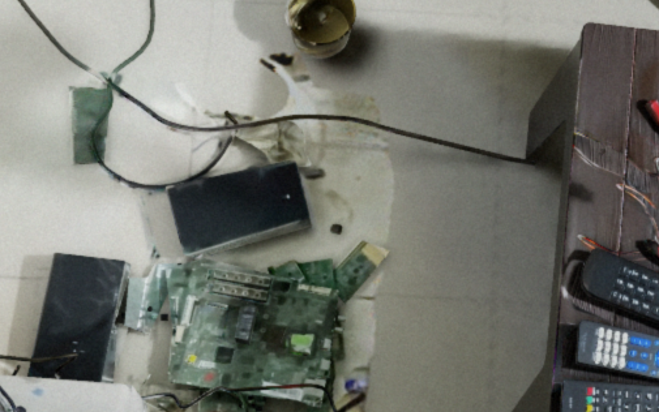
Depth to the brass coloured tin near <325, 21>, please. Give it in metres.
2.10 m
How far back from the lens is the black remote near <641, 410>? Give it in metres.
1.59 m
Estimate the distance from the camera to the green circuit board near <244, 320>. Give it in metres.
1.94 m
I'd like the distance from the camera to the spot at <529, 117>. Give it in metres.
2.07 m
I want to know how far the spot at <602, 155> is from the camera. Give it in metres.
1.69 m
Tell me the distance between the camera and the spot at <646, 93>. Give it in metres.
1.71 m
